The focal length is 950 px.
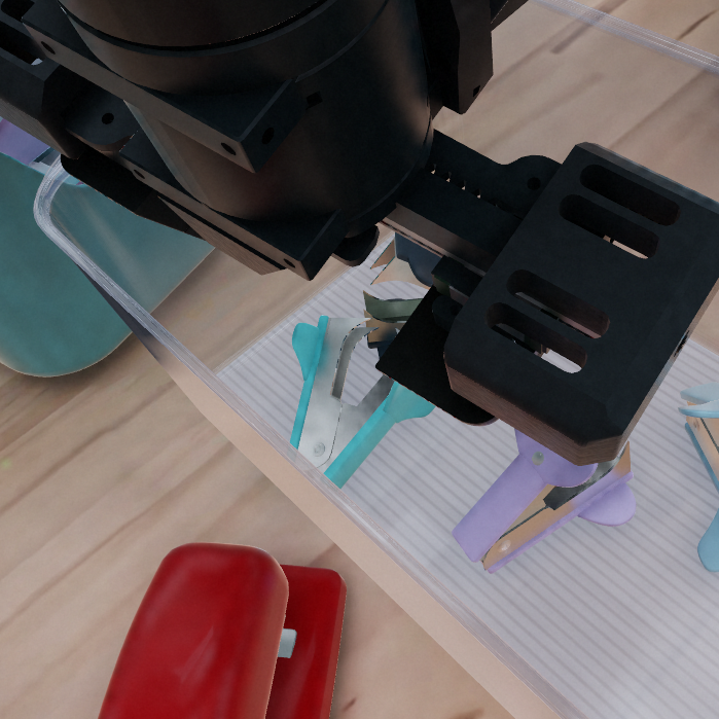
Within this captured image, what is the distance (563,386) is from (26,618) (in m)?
0.210

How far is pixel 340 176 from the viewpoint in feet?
0.570

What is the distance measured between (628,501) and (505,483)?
0.043m

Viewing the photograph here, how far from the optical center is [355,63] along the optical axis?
0.151 metres

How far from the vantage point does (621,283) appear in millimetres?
172

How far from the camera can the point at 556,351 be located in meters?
0.180

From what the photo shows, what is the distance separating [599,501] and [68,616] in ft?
0.547

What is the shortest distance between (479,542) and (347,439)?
0.058m

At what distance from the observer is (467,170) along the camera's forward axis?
202 mm

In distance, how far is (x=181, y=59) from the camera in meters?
0.138

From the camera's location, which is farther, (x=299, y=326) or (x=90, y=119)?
(x=299, y=326)

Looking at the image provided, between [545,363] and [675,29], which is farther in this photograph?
[675,29]

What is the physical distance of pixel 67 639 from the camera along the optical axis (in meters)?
0.299

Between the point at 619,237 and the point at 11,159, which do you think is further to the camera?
the point at 11,159

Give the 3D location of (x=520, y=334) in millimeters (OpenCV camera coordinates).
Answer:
(33, -5, 196)

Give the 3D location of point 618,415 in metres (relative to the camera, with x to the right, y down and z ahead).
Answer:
(0.046, 0.010, 0.167)

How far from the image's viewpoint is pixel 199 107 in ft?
0.478
